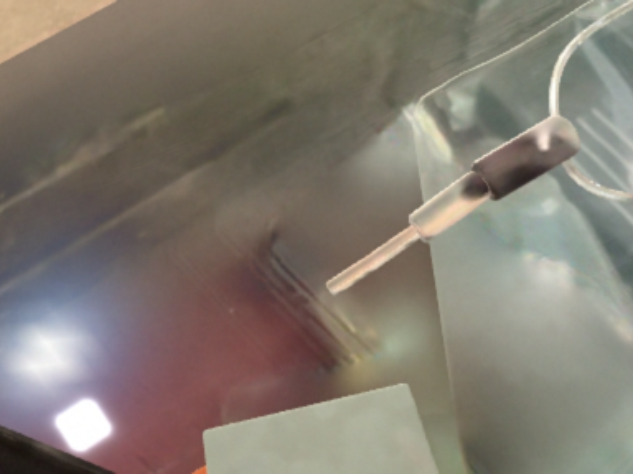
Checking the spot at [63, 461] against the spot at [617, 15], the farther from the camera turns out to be the spot at [617, 15].
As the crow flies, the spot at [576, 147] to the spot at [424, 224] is four centimetres.
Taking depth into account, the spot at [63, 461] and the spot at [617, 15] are sixteen centimetres apart.
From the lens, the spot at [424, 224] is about fourteen centimetres away.
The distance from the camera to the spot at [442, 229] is fourteen centimetres.
